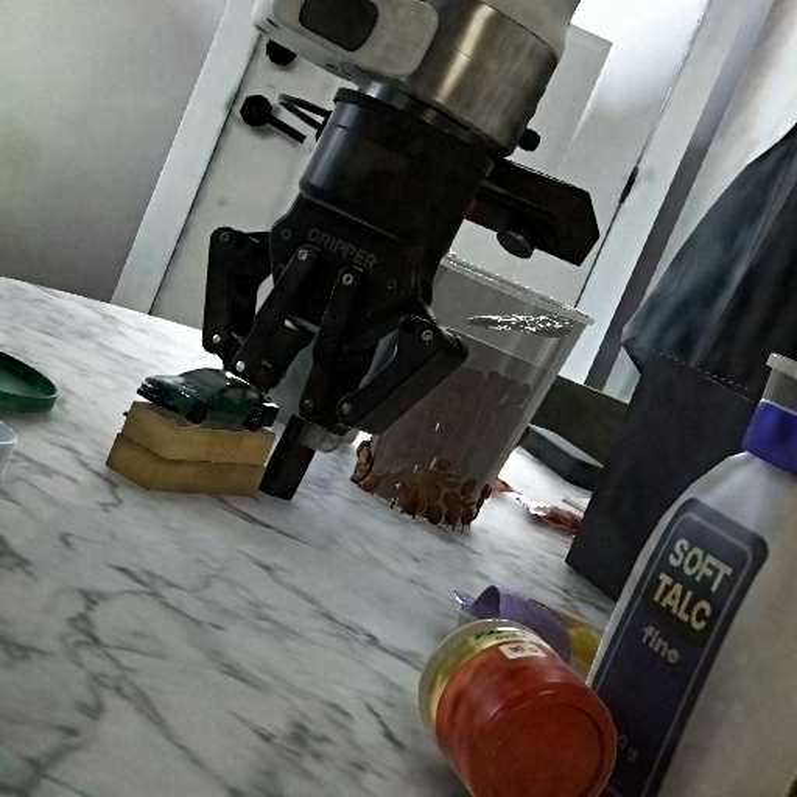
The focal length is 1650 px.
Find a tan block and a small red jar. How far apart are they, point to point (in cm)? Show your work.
Tan block: pixel (129, 455), depth: about 66.0 cm
Small red jar: pixel (455, 702), depth: about 46.5 cm
Offset across the image: about 13.9 cm
Depth offset = 66.0 - 46.5 = 19.5 cm
Distance = sqrt(offset across the image^2 + depth offset^2) = sqrt(13.9^2 + 19.5^2) = 23.9 cm
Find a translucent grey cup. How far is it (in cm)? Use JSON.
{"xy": [489, 307], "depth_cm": 79.4}
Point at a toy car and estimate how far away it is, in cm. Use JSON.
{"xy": [196, 386], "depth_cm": 67.2}
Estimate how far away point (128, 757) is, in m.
0.402
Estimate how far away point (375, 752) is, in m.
0.475
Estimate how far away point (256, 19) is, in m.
0.721
